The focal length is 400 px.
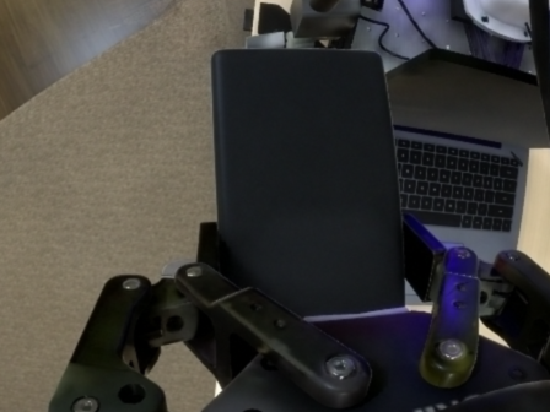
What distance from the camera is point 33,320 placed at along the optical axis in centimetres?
119.2

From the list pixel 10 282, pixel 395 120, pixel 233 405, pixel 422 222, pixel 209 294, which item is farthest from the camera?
pixel 10 282

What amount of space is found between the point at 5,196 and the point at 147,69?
651 millimetres

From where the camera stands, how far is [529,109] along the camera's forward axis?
280 millimetres

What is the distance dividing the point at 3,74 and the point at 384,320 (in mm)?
1445

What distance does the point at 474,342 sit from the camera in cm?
7.8

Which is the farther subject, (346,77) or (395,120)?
(395,120)

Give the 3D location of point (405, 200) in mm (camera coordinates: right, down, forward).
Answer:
(169, -6, 499)

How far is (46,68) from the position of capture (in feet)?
3.63

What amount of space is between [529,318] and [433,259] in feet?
0.13

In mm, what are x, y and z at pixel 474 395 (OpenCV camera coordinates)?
(43, 40, 72)

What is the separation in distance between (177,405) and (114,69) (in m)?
1.18

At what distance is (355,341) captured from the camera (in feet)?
0.30

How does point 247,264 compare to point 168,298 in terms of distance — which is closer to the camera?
point 168,298

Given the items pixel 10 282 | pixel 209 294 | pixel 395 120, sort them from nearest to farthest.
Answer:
1. pixel 209 294
2. pixel 395 120
3. pixel 10 282

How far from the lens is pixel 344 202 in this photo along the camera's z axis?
6.02 inches

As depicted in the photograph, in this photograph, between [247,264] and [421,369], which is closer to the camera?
[421,369]

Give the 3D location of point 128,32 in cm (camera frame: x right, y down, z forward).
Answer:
(-46.1, -55.5, 113.1)

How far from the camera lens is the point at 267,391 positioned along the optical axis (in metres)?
0.08

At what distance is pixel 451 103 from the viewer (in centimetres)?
31.3

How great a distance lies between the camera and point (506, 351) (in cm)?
8.4

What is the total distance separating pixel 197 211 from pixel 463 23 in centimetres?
93.9

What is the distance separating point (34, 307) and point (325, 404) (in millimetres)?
1433
